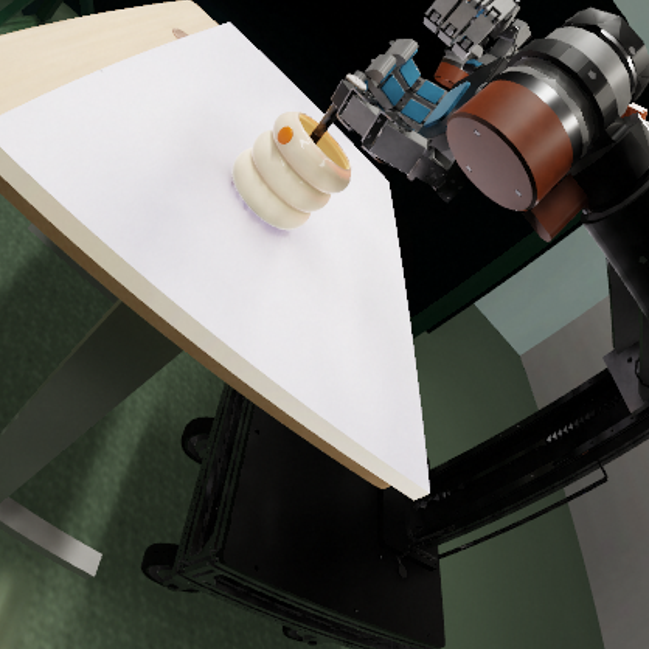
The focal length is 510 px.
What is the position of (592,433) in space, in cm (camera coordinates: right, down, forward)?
(47.7, 20.8, 81.8)

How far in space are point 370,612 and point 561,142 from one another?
0.831 m

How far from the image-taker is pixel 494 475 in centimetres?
93.0

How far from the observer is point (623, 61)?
0.235 meters

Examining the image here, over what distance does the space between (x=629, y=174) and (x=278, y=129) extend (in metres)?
0.345

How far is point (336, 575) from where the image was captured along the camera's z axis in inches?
31.53

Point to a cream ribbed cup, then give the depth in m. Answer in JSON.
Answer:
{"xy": [274, 166], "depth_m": 0.486}

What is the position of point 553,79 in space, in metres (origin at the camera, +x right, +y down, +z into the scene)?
(0.124, -0.126, 0.229)

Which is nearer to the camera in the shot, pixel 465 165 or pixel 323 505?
pixel 465 165

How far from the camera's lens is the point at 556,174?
0.244m

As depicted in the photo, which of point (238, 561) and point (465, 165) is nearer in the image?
point (465, 165)

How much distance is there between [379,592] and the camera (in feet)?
2.798

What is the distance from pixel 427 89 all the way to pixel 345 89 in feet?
0.442

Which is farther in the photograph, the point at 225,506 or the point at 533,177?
the point at 225,506

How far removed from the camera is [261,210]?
1.672 feet

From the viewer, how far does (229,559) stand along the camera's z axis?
0.663 m

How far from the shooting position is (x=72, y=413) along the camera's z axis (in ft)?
1.690

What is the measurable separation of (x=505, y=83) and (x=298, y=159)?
26.7 cm
